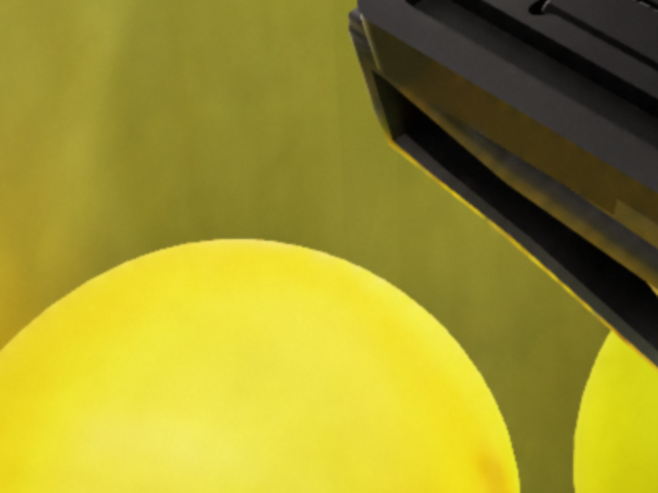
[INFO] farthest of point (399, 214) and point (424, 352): Point (399, 214).
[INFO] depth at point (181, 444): 36.3 centimeters.
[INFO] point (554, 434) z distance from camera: 48.1 centimeters.
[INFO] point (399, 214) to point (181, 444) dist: 10.8 centimeters.
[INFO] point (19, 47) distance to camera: 40.6 centimeters.
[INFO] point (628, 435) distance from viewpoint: 38.7 centimeters.
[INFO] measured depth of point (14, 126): 40.7 centimeters.
